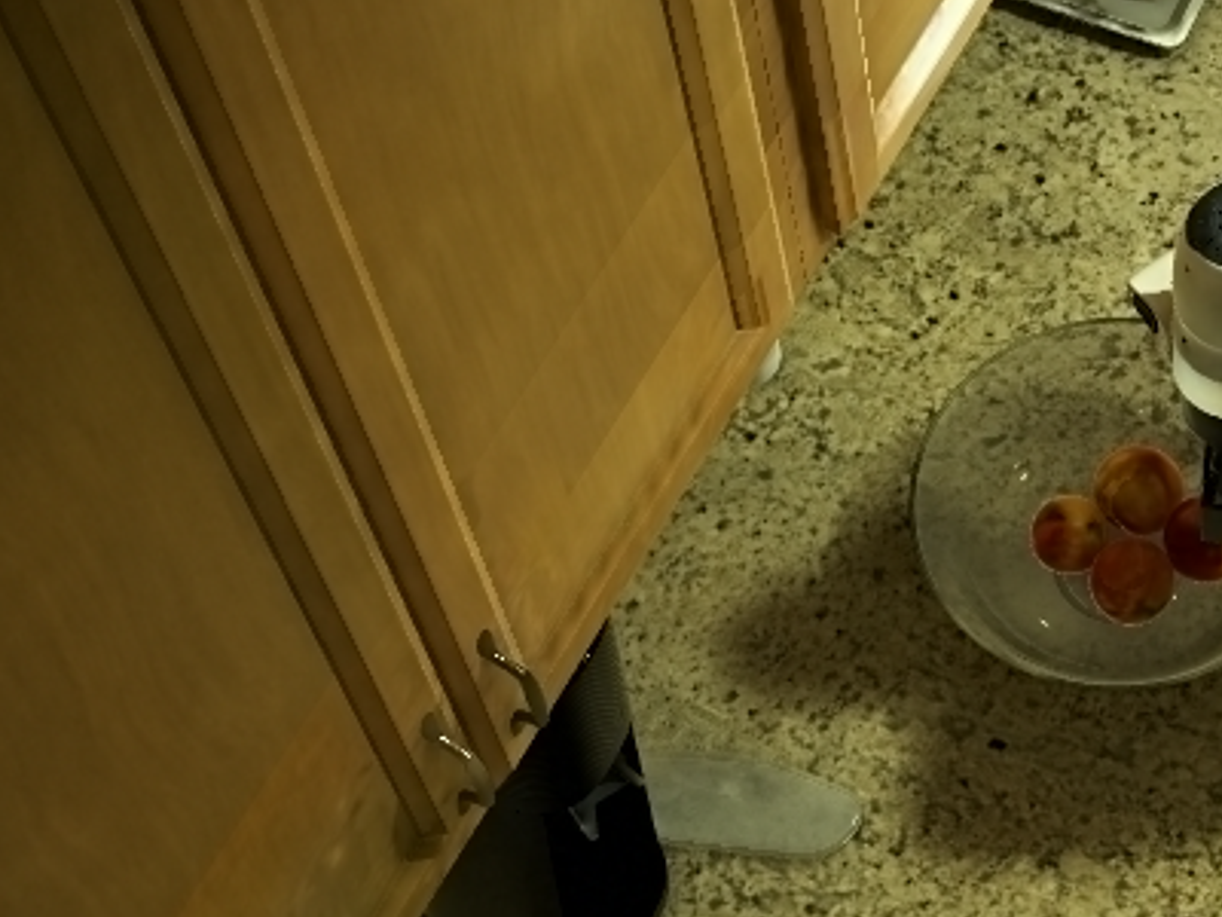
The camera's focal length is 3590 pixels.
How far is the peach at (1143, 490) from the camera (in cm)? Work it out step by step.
True span ≈ 6.5 cm
Endpoints: (1094, 490), (1185, 490)
Span in pixels = 1185 - 1094 = 91 px
Depth = focal length * true span / span in pixels = 3590 * 6.5 / 91 = 256.4 cm
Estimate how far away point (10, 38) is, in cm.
128.8
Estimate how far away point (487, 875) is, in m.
2.381
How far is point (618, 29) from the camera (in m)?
1.767
